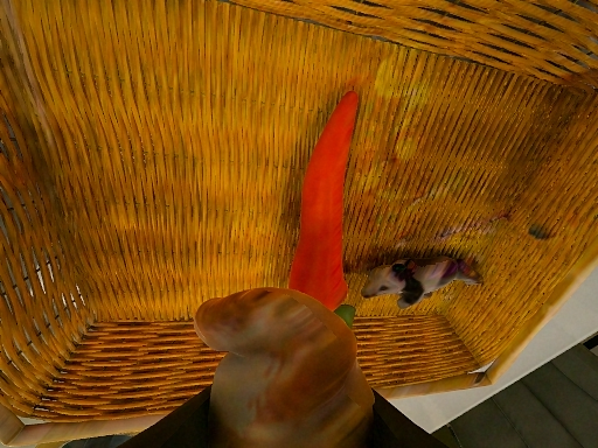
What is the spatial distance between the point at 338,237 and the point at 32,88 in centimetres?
18.4

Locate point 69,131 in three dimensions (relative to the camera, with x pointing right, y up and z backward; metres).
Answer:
(-0.127, 0.052, -0.134)

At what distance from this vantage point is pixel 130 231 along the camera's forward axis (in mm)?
169

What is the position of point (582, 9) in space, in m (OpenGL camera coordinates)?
(0.131, 0.099, -0.112)

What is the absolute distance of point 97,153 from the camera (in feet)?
0.46

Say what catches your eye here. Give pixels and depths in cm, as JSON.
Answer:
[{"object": "orange carrot", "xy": [320, 284], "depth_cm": 16.5}]

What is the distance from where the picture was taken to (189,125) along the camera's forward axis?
141mm

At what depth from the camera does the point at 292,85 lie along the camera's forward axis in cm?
14.0

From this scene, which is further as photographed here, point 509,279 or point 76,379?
point 509,279

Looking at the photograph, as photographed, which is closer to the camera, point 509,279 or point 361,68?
point 361,68

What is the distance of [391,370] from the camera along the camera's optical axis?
22.5 centimetres

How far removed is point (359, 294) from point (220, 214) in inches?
5.86

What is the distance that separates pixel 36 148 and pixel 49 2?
73 millimetres

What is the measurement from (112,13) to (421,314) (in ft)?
1.08

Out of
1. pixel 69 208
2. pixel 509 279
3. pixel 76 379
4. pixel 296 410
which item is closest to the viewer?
pixel 296 410

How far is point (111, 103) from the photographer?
0.430 ft

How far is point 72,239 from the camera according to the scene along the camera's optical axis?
0.17 meters

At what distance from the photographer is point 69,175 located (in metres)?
0.14
